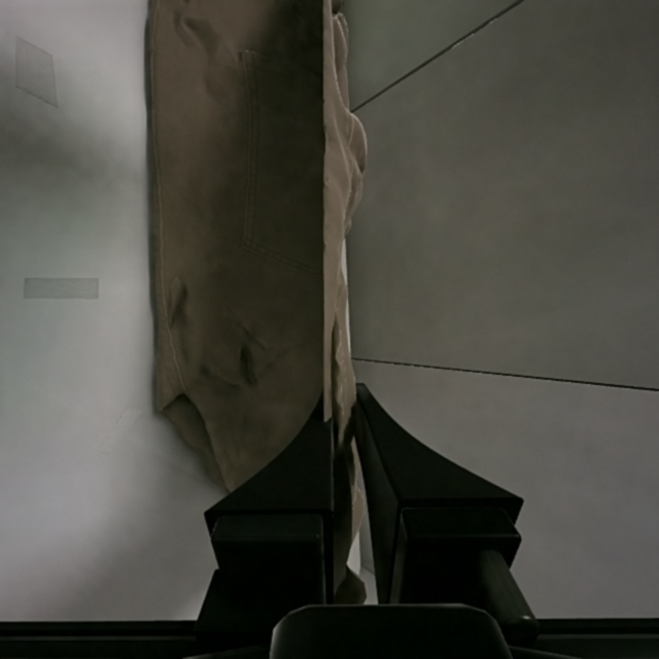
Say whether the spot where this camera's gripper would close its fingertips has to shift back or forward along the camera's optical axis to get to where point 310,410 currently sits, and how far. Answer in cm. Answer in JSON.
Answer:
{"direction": "forward", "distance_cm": 7.6}

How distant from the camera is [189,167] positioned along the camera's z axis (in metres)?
0.18

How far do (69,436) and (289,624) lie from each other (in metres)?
0.21

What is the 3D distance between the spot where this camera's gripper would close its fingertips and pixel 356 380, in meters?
0.33

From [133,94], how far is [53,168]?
8.5 centimetres

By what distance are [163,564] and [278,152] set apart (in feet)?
1.13

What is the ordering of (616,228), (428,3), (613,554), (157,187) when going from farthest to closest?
(428,3)
(613,554)
(616,228)
(157,187)

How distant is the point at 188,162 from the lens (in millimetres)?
180

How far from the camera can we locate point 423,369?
35.6 cm

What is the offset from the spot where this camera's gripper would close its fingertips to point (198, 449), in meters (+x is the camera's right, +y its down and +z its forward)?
(-0.123, 0.072, 0.094)

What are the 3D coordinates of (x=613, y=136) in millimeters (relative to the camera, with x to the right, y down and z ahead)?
(265, -180, 222)

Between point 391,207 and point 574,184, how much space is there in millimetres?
197

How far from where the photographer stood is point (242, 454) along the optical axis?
7.26 inches

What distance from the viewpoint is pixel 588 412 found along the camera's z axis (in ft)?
0.83

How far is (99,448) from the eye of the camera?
16.4 cm

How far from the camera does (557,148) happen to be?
0.24 meters

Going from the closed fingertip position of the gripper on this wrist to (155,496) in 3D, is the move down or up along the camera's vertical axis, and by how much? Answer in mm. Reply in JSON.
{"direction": "down", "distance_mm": 100}

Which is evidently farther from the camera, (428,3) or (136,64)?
(428,3)

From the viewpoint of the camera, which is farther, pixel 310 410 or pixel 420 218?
pixel 420 218

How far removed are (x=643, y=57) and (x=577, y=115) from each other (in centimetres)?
4.7

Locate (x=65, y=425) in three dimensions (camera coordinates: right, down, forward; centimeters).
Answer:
(-16.9, 6.2, 15.2)

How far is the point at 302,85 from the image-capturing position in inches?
7.55

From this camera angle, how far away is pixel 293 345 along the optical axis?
0.19m

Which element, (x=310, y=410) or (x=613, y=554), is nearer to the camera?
(x=310, y=410)

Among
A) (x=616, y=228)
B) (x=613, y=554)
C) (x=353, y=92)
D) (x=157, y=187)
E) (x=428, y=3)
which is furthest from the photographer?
(x=353, y=92)

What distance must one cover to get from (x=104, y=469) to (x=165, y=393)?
62 millimetres

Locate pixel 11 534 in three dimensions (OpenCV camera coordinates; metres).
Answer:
(-0.182, 0.118, 0.136)
